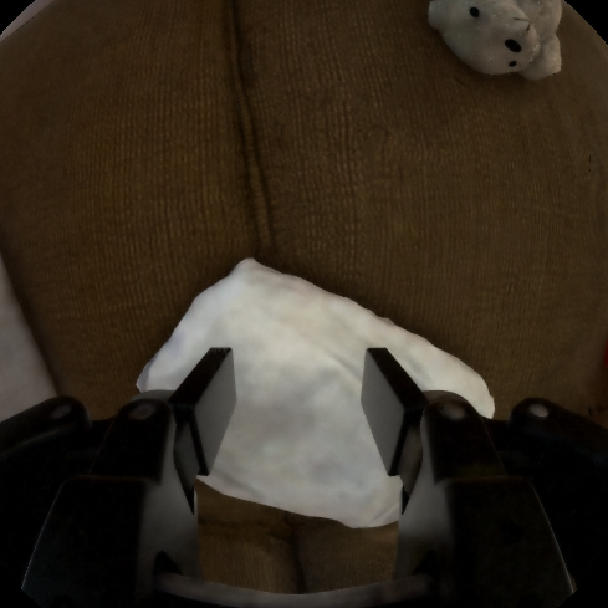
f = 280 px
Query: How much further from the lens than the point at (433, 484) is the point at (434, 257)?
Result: 11.6 centimeters
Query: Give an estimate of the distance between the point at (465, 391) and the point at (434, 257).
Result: 7.9 centimeters
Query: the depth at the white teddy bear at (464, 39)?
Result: 9.2 centimeters
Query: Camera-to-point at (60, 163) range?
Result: 11.0 centimeters
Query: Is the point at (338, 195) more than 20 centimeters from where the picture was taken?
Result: No
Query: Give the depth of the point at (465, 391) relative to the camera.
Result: 13.4 centimeters
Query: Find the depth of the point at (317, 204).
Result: 13.8 centimeters
